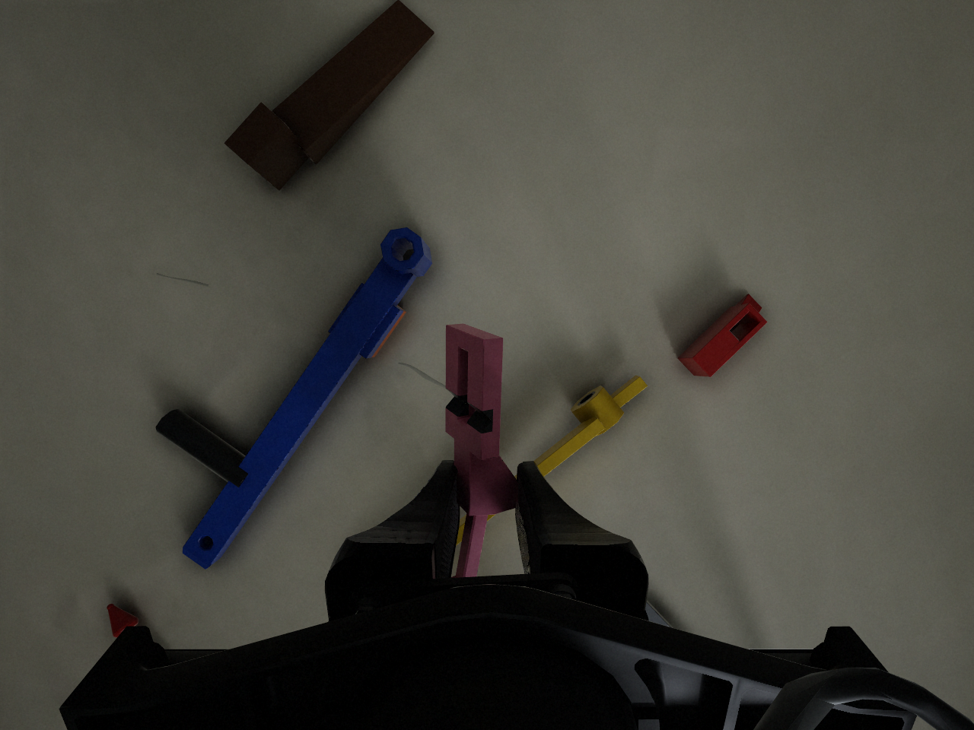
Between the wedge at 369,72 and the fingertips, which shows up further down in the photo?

the fingertips

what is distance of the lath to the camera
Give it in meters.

0.228 meters

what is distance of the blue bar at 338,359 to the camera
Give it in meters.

0.228 meters

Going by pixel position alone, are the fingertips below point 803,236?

yes

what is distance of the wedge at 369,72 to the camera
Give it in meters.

0.237 meters

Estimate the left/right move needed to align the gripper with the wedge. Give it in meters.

0.057 meters to the left

